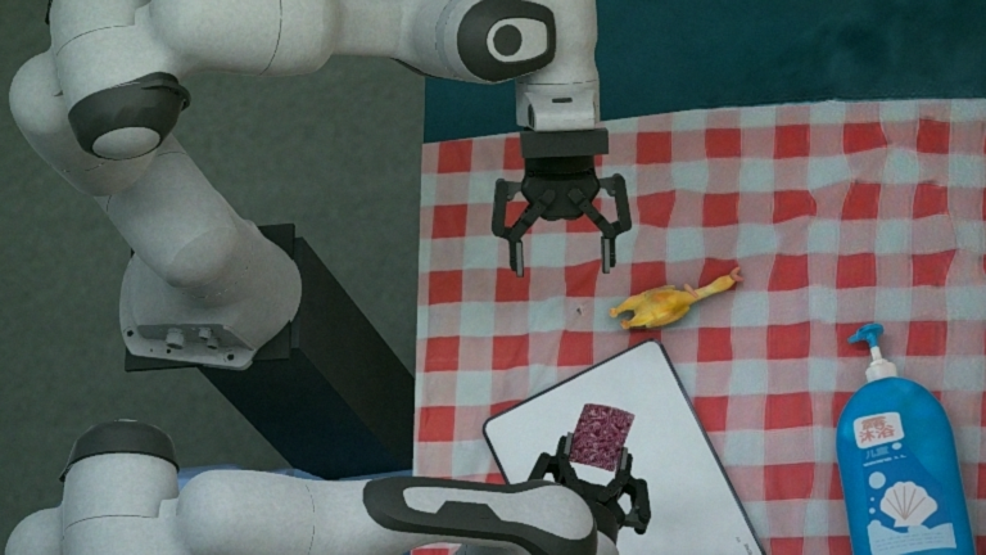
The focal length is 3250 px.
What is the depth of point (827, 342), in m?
3.651
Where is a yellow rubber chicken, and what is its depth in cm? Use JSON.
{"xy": [668, 303], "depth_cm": 367.9}
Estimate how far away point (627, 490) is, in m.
3.422
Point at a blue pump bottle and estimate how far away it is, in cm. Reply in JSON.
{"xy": [907, 449], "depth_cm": 351.8}
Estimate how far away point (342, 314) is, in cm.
400.2
